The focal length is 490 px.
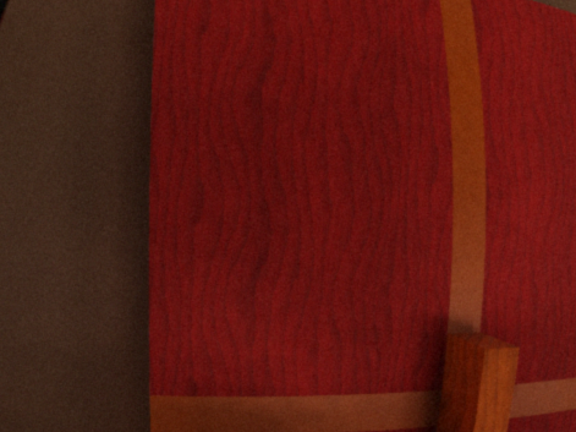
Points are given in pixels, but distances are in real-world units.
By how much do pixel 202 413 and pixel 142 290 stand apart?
0.05 m

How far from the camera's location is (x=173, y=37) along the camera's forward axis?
0.509 feet

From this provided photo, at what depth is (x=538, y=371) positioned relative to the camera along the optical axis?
17.4cm

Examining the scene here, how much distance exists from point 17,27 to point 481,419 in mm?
219

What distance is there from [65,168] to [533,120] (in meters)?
0.18

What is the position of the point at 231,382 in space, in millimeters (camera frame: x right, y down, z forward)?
(-18, 54, 154)

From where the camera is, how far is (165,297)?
15.2cm

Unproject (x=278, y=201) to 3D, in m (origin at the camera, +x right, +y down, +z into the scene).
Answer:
(-0.003, -0.005, 0.159)

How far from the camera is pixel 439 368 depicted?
0.17m

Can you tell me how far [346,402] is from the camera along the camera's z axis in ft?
0.53

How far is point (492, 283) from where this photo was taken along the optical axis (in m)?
0.17

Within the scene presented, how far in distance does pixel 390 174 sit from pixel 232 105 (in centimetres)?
5.7

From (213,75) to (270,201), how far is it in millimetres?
45

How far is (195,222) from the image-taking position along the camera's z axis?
15.4 cm

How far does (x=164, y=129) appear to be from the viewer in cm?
15.4

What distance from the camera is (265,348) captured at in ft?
0.51

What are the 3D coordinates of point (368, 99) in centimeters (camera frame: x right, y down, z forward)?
(2.8, -4.0, 16.5)
